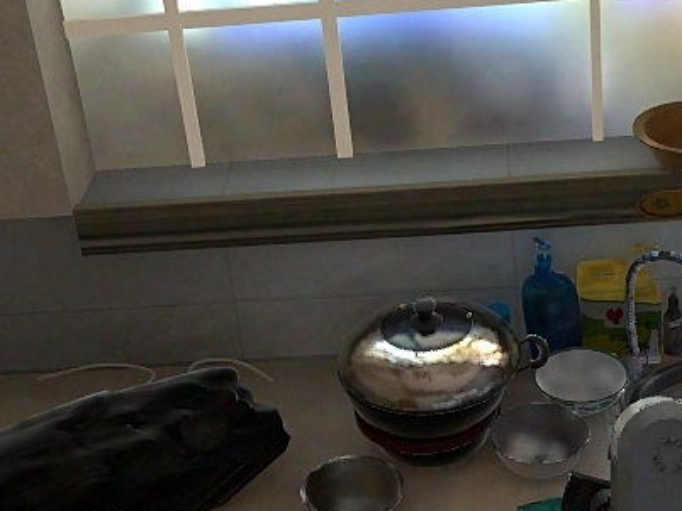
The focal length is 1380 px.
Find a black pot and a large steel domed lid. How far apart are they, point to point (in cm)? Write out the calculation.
Black pot: pixel (450, 442), depth ~ 253.4 cm
Large steel domed lid: pixel (382, 352), depth ~ 253.1 cm
Offset across the image ~ 20.7 cm
Depth offset = 253.4 - 253.1 = 0.3 cm
Distance = sqrt(offset across the image**2 + depth offset**2) = sqrt(20.7**2 + 0.3**2) = 20.7 cm
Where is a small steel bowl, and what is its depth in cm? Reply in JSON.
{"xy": [338, 496], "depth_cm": 254.5}
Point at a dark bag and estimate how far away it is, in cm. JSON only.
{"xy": [109, 437], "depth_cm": 258.6}
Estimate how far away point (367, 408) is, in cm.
252.8
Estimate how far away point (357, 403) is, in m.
2.553
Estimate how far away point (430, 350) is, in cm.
250.9
